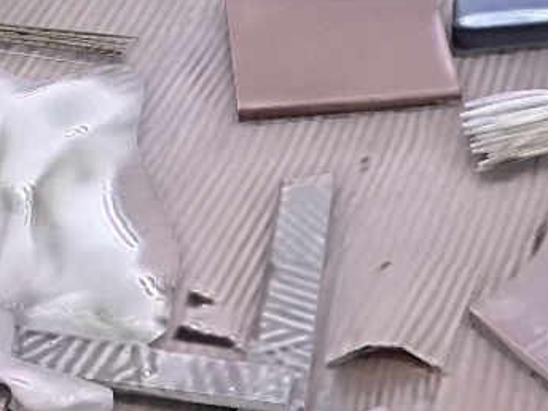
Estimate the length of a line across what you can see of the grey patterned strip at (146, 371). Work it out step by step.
Actual size ~ 15.6 cm
Edge pixels: (12, 350), (289, 394)
Apparent size = sqrt((289 - 12)**2 + (394 - 350)**2) = 280 px
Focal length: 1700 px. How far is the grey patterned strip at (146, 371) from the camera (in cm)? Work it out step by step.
Distance from the camera = focal length * actual size / apparent size = 1700 * 15.6 / 280 = 94.7 cm
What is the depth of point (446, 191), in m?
1.092
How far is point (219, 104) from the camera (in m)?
1.167
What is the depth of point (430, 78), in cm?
117.7
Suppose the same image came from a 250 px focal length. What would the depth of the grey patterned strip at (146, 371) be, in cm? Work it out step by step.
Distance from the camera = focal length * actual size / apparent size = 250 * 15.6 / 280 = 13.9 cm
